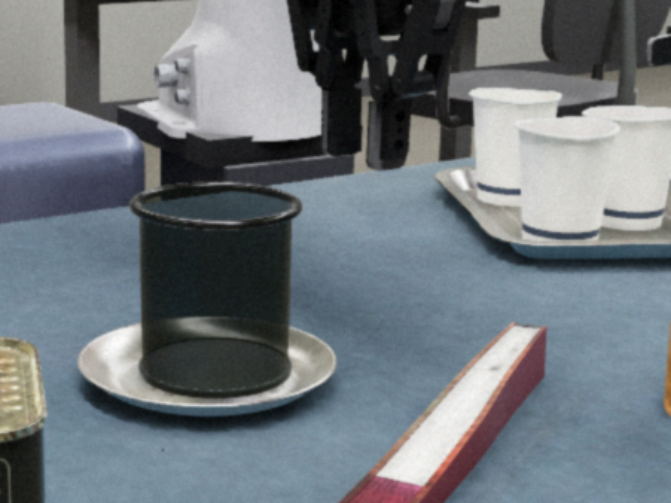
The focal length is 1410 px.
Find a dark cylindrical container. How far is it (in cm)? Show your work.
Pixel: (213, 326)
Endpoints: (141, 290), (289, 290)
Apparent size = 289 - 141 = 148 px
True size ≈ 7.9 cm
Distance = focal length × true size / apparent size = 1410 × 7.9 / 148 = 75.3 cm
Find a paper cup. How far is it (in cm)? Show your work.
Pixel: (563, 161)
Endpoints: (521, 178), (608, 178)
Apparent size = 608 - 521 = 87 px
True size ≈ 6.1 cm
Distance = focal length × true size / apparent size = 1410 × 6.1 / 87 = 98.9 cm
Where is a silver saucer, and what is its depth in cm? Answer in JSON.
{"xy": [316, 362], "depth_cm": 77.8}
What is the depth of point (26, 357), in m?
0.558
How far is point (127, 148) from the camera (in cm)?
131.6
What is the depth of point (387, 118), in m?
0.750
